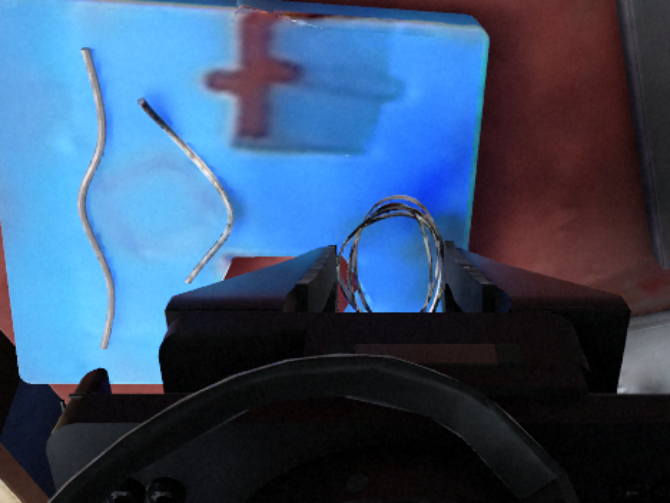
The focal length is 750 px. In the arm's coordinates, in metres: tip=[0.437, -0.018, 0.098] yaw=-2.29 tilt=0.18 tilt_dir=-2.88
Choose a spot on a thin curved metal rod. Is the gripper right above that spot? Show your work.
Thin curved metal rod: at (108, 331)
Where the gripper would land: (373, 208)
Offset right in the image ≈ -0.087 m
Offset up in the image ≈ -0.037 m
Image right, in the arm's axes = (cos(yaw), sin(yaw)) = (cos(-2.29), sin(-2.29)) = (-0.659, -0.752)
Image up, in the arm's axes = (-sin(yaw), cos(yaw)) = (0.752, -0.659)
Move = offset right × image right + offset up × image up = -0.087 × (-0.659, -0.752) + (-0.037) × (0.752, -0.659) = (0.030, 0.090) m
Target = tip + move = (0.437, -0.018) + (0.030, 0.090) = (0.467, 0.072) m
Distance to move = √(0.030² + 0.090²) = 0.095 m
Lined up (within 0.02 m)? 0.095 ≥ 0.02, so no
